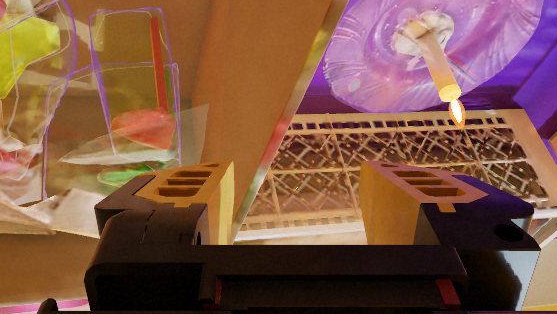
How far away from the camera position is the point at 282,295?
0.094 meters

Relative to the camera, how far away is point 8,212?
0.354 m

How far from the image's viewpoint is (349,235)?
1.589ft

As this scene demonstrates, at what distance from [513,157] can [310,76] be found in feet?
1.455

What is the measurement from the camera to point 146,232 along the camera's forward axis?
0.106 meters

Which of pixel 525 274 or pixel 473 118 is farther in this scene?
pixel 473 118

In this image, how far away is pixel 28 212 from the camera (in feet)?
1.189

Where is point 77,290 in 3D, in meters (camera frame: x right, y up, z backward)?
(-0.140, -0.093, -0.375)

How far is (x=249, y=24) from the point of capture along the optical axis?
315 millimetres

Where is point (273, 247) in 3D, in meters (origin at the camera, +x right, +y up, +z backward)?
(-0.001, -0.017, -0.103)

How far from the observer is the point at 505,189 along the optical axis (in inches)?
22.64

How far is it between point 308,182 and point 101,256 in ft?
1.414

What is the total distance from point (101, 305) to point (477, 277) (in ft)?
0.253

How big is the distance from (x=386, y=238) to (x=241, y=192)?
7.03 inches

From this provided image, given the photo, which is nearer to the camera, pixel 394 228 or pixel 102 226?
pixel 102 226

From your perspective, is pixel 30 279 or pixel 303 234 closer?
pixel 30 279

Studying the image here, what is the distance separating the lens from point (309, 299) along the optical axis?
0.094 m

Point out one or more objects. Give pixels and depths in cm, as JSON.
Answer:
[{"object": "bagged red scoop", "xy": [127, 90], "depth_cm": 34.6}, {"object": "candle", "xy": [410, 40], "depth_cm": 48.3}]
